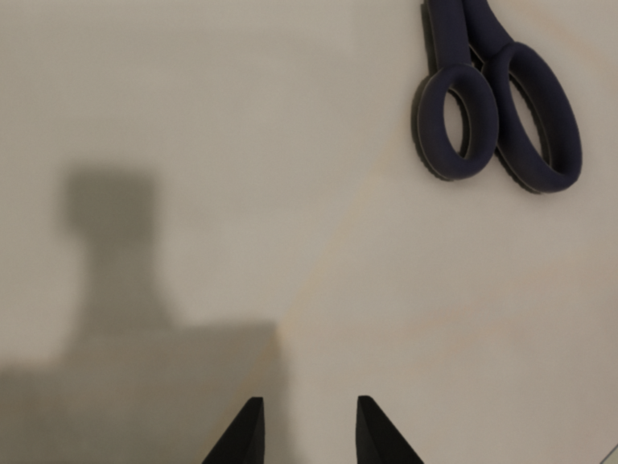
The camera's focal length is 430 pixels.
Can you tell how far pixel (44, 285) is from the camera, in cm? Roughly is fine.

Estimated at 16 centimeters.

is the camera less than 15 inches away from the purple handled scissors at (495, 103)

Yes.

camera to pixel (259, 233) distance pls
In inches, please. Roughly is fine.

7 inches from the camera.

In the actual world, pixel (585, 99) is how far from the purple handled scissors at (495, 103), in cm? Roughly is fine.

It's about 7 centimeters.

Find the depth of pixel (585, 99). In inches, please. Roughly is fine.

It's 9 inches away.

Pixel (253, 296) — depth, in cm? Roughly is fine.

Approximately 18 centimeters.

